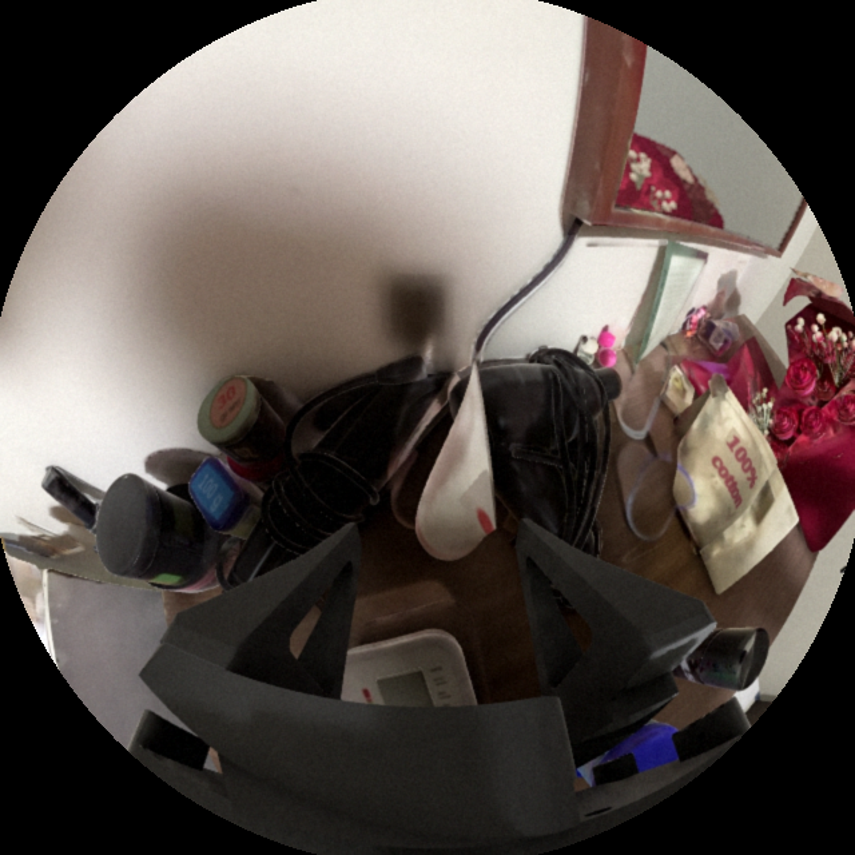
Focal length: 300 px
### Gripper needs to go left or right to reach the black hair straightener at pixel (317, 505)?
left

### What is the remaining forward travel for the fingers to reach the black tripod stand at pixel (94, 508)?
about 4.5cm

### If I'm the end effector, what's the offset to the black jar at pixel (183, 540) from my fingertips?
left: 19.9cm; down: 7.0cm; forward: 4.0cm

